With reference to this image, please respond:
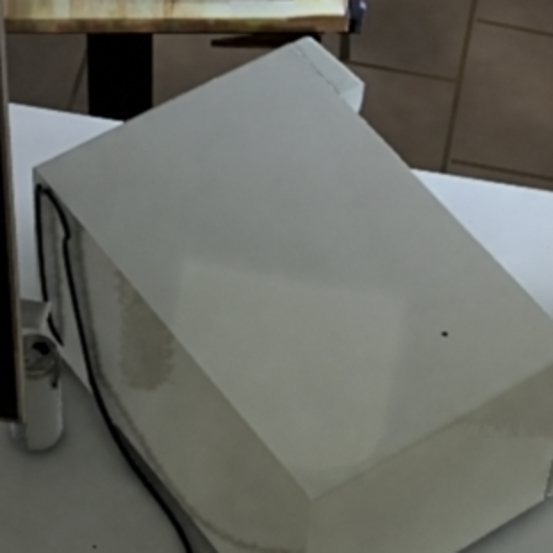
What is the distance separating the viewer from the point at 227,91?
294.9 centimetres

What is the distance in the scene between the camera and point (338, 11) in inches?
136.25

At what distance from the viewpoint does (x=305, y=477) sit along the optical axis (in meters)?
2.631

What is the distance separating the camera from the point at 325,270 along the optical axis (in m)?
2.797

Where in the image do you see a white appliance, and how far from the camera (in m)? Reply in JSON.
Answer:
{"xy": [259, 332], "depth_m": 2.740}

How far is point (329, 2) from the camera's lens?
11.386 ft

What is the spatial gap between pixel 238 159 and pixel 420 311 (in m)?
0.283

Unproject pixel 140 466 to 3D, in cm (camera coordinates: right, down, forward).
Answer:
(-15.7, 21.8, 300.5)

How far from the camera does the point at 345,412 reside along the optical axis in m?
2.682

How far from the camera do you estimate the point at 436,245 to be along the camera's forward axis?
2.826m

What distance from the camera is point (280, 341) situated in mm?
2734

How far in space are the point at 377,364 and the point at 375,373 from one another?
0.012 metres

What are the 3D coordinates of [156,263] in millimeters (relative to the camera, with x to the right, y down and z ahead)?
(-129, -14, 2791)

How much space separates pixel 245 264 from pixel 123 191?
0.165 m

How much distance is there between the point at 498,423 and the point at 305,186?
1.128 feet
